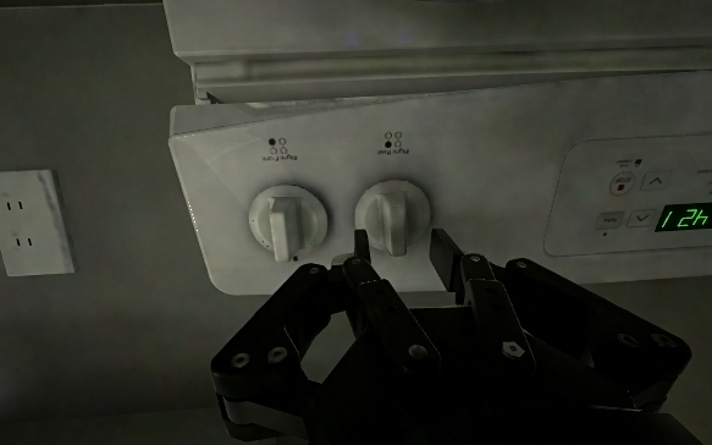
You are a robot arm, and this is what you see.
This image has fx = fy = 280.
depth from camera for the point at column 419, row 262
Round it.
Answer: 22 cm.
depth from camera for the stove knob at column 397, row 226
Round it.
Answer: 17 cm.
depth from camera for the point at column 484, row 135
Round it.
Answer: 18 cm.
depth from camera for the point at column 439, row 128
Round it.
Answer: 18 cm.
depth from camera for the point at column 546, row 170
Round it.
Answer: 19 cm.
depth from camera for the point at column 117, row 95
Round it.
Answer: 30 cm.
